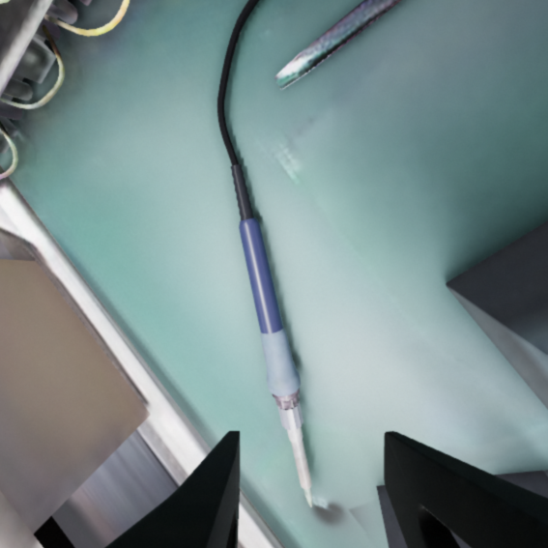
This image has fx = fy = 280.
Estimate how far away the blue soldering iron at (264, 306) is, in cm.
19.6
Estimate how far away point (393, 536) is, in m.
0.173
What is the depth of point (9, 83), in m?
0.194
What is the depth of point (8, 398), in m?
0.179
